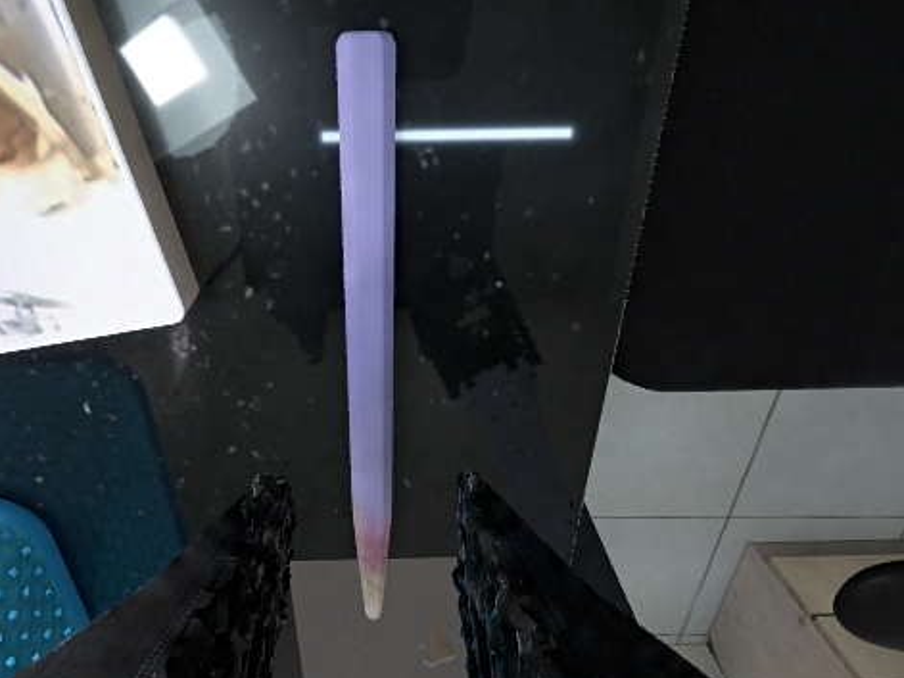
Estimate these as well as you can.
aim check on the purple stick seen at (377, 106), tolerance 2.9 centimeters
No.
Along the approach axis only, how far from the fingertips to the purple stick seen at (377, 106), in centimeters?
Roughly 2.4 centimeters.
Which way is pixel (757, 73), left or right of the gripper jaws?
Right.
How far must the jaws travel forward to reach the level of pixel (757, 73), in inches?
Roughly 11.0 inches.
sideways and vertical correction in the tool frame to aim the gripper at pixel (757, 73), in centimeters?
Right 21.2 centimeters, up 5.4 centimeters.
